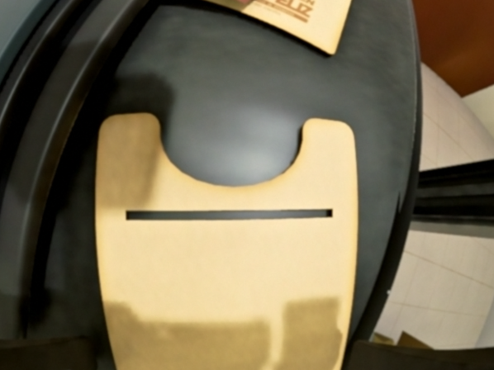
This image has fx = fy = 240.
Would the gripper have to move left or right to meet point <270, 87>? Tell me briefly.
right

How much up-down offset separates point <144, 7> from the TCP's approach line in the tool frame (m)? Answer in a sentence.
Jog 0.133 meters up.

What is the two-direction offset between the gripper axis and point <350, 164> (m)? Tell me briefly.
About 0.044 meters right and 0.066 meters up.

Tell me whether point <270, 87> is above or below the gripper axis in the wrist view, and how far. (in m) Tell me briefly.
Roughly 0.092 meters up.

